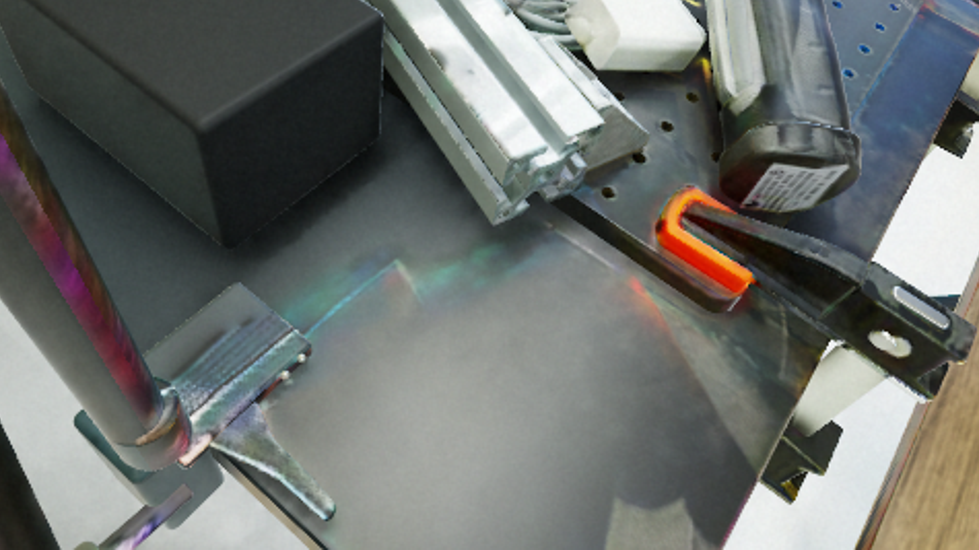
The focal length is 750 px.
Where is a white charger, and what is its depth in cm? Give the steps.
Position in the image: (619, 38)
Endpoints: (564, 20), (704, 35)
Size in the image = sqrt((704 - 564)**2 + (35 - 20)**2) = 141 px
Physical size ~ 6.2 cm
Distance = focal length * physical size / size in the image = 750 * 6.2 / 141 = 33.0 cm
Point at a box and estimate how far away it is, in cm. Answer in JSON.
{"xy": [143, 29], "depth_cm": 23.1}
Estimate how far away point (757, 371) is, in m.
0.269
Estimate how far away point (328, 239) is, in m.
0.276
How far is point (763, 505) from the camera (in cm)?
100.6
